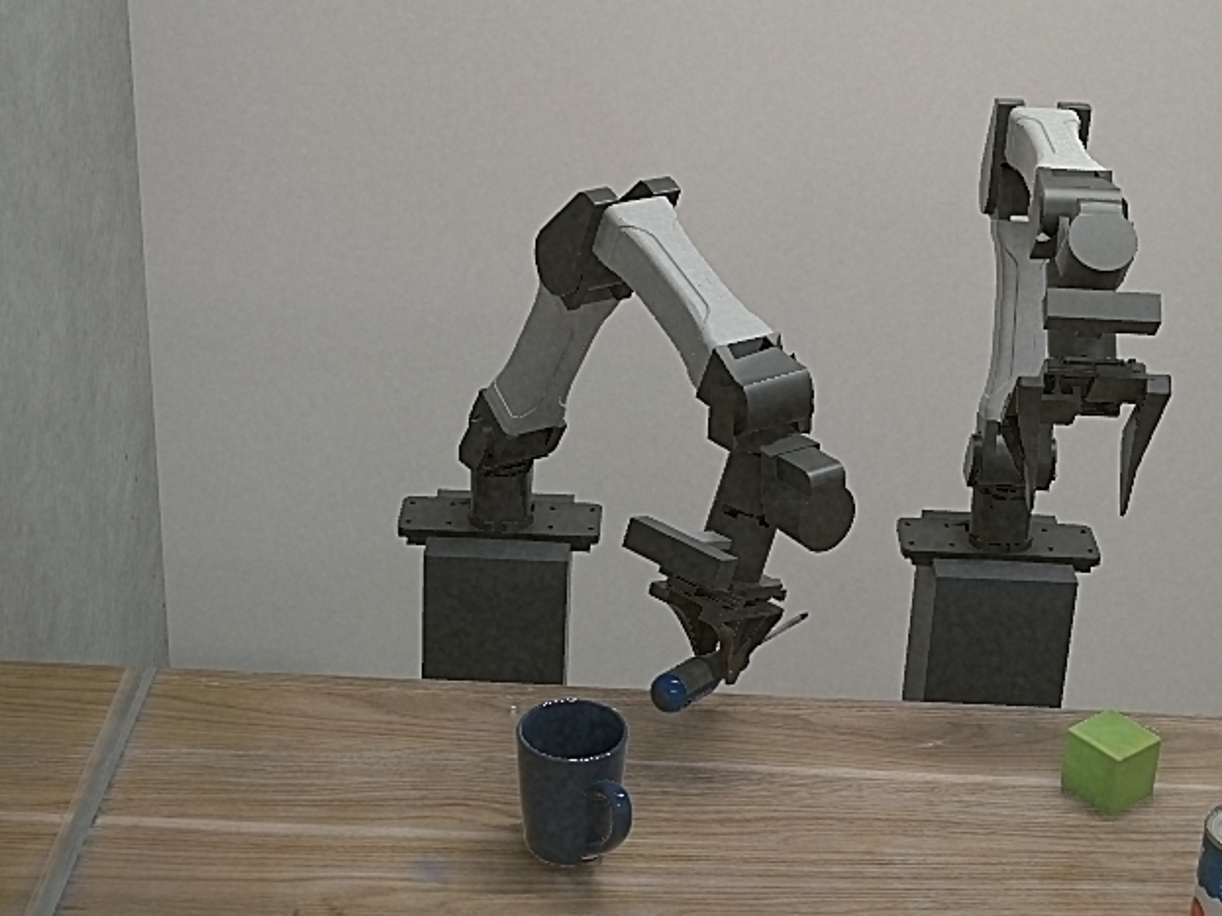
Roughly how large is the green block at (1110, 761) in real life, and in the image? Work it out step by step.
Actual size ≈ 8.4 cm
Endpoints: (1067, 736), (1153, 787)
Size in pixels = √((1153 - 1067)² + (787 - 736)²) = 100 px
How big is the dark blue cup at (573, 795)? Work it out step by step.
Actual size ≈ 12.4 cm
Endpoints: (571, 698), (576, 864)
Size in pixels = √((576 - 571)² + (864 - 698)²) = 166 px
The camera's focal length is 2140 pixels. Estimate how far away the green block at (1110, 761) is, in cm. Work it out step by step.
Depth = focal length · actual size / size in pixels = 2140 · 8.4 / 100 = 179.8 cm
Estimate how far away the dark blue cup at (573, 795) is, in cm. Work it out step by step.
Depth = focal length · actual size / size in pixels = 2140 · 12.4 / 166 = 159.9 cm
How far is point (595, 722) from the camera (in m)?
1.658
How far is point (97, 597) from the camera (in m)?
2.469
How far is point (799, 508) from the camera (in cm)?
166.7
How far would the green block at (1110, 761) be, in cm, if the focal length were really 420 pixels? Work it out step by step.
Depth = focal length · actual size / size in pixels = 420 · 8.4 / 100 = 35.3 cm
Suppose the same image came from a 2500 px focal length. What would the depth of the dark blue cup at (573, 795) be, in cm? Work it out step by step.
Depth = focal length · actual size / size in pixels = 2500 · 12.4 / 166 = 186.7 cm
